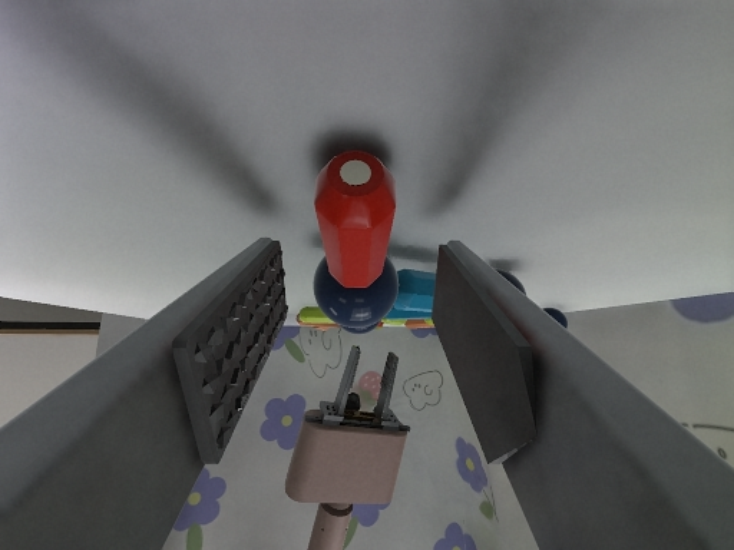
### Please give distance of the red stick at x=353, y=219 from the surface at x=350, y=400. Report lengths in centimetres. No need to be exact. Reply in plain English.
Taking depth into account, the red stick at x=353, y=219 and the surface at x=350, y=400 are 43 cm apart.

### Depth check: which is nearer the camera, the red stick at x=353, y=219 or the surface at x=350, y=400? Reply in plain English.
Of the two, the red stick at x=353, y=219 and the surface at x=350, y=400, the one nearest the camera is the red stick at x=353, y=219.

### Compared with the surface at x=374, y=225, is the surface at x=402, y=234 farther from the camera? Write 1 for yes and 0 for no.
1

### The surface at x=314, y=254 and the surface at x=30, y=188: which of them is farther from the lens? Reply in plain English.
When the surface at x=314, y=254 and the surface at x=30, y=188 are compared by camera distance, the farther is the surface at x=314, y=254.

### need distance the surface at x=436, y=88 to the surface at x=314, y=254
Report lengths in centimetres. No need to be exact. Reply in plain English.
The surface at x=436, y=88 and the surface at x=314, y=254 are 10 cm apart.

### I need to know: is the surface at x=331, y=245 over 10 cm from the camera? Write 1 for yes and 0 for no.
0

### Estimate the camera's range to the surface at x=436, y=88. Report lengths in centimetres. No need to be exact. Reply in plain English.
The camera is separated from the surface at x=436, y=88 by 5 cm.

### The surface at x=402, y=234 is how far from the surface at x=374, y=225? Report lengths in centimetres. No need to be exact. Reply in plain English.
A string stretched from the surface at x=374, y=225 to the surface at x=402, y=234 would measure 5 cm.

